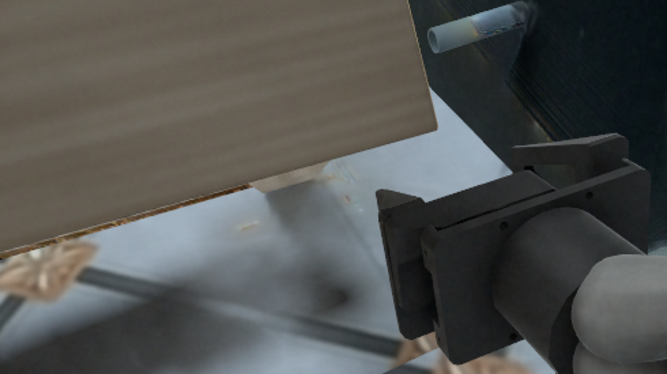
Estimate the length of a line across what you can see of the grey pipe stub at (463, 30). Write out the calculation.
Actual size ~ 9.0 cm
Opposite edges: (428, 42), (527, 11)
Size in pixels = sqrt((527 - 428)**2 + (42 - 11)**2) = 104 px
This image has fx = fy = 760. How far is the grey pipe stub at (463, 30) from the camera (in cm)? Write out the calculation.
Depth = focal length * actual size / size in pixels = 760 * 9.0 / 104 = 65.8 cm
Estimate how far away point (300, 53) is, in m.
0.227
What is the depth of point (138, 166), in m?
0.216
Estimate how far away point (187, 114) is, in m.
0.218
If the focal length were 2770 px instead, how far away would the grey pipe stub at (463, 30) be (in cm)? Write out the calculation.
Depth = focal length * actual size / size in pixels = 2770 * 9.0 / 104 = 239.7 cm
